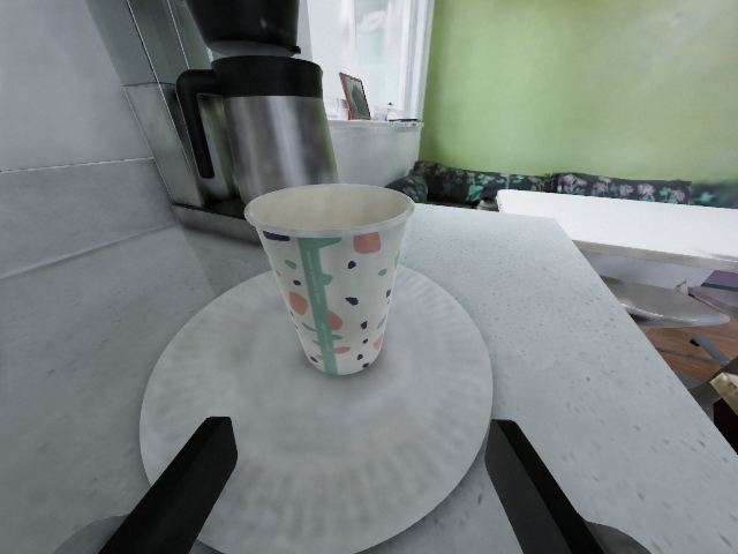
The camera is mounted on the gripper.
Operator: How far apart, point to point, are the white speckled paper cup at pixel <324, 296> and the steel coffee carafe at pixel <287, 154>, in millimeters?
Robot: The segment joining the white speckled paper cup at pixel <324, 296> and the steel coffee carafe at pixel <287, 154> has a length of 256mm.
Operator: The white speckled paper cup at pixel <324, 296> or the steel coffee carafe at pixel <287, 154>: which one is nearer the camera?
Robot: Between the white speckled paper cup at pixel <324, 296> and the steel coffee carafe at pixel <287, 154>, the lens is nearest to the white speckled paper cup.
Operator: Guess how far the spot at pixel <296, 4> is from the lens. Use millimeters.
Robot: The camera sees the spot at pixel <296, 4> at a depth of 274mm.
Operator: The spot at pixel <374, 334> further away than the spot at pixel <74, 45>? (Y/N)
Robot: N
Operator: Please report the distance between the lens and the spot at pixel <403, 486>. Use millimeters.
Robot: The spot at pixel <403, 486> lies at roughly 106mm from the camera.
